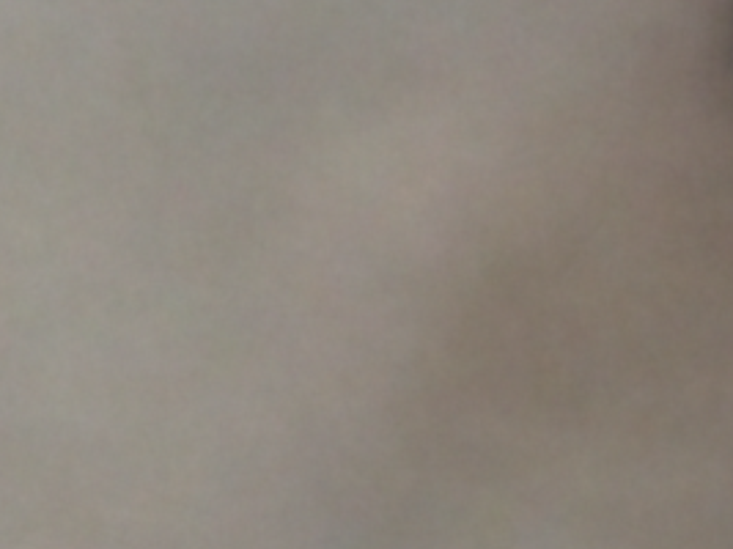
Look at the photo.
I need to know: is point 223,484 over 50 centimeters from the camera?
No
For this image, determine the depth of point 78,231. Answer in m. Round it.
0.25
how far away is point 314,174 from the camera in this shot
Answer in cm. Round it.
25
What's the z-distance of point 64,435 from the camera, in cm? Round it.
29
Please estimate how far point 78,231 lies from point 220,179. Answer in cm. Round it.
3
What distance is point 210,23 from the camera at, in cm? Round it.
22
